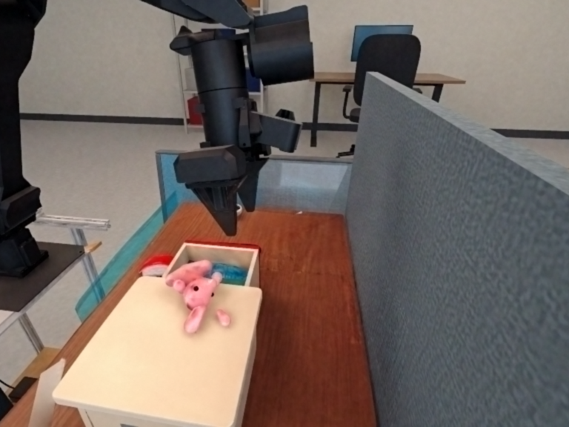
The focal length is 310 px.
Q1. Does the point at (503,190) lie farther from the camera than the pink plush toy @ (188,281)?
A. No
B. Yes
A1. A.

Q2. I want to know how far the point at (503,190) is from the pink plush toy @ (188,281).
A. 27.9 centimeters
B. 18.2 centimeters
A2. A.

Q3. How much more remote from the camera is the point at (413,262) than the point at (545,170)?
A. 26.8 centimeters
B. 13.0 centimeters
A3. B.

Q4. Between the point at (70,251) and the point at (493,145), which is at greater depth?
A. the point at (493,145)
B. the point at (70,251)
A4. B.

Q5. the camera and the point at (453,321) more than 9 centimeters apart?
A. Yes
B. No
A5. A.

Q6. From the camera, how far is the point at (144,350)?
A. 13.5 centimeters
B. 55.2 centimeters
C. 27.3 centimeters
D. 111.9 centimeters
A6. C.

